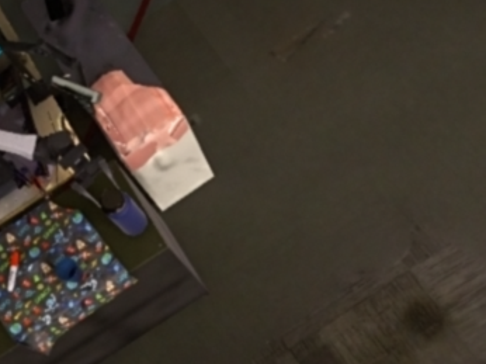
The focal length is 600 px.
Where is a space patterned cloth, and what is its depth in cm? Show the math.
Location: (35, 314)
Opposite edges: (6, 227), (81, 318)
Size in pixels = sqrt((81 - 6)**2 + (318 - 227)**2) = 118 px
True size ~ 42.9 cm
Depth = focal length * true size / size in pixels = 600 * 42.9 / 118 = 218.1 cm
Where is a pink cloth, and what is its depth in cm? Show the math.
Location: (134, 118)
Opposite edges: (110, 71), (161, 148)
Size in pixels = sqrt((161 - 110)**2 + (148 - 71)**2) = 92 px
True size ~ 35.0 cm
Depth = focal length * true size / size in pixels = 600 * 35.0 / 92 = 228.3 cm
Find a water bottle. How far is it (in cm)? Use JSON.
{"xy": [128, 214], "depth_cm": 184.0}
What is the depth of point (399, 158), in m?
2.63
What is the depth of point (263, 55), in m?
2.95
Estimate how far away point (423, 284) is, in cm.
245.8
